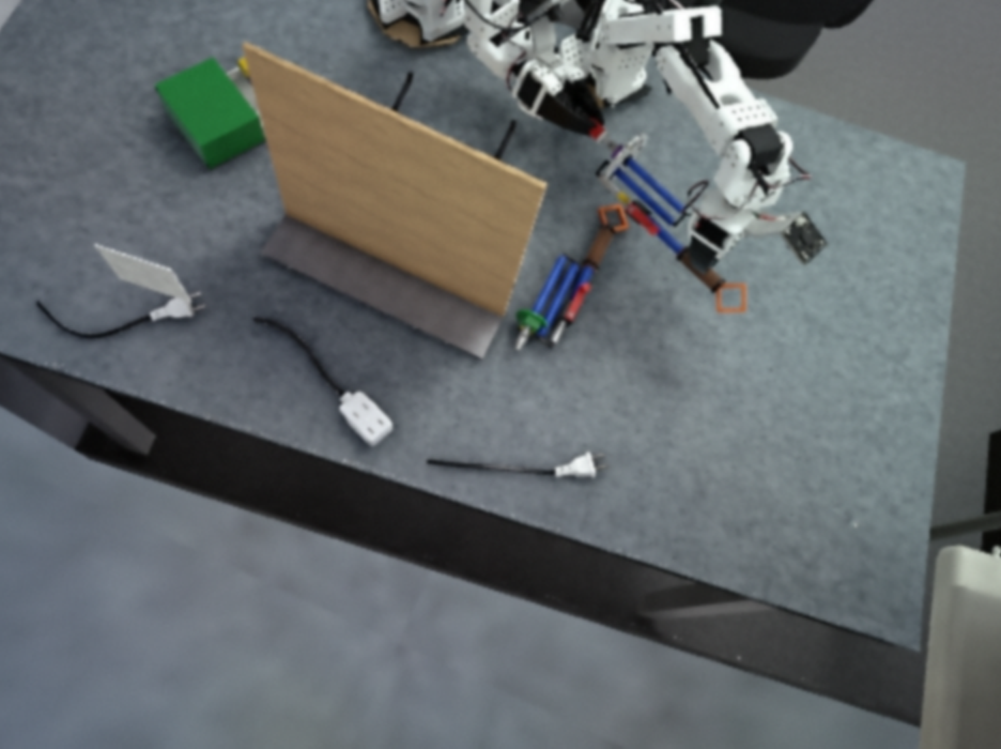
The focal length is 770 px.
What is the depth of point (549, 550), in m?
1.501
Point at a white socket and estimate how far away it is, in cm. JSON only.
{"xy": [355, 415], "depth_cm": 76.8}
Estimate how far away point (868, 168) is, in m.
0.969
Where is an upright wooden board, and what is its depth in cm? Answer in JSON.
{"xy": [442, 243], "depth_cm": 73.8}
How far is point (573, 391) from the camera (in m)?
0.817
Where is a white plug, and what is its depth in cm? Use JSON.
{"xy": [184, 306], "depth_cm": 77.4}
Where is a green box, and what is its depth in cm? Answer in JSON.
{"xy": [194, 98], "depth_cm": 81.9}
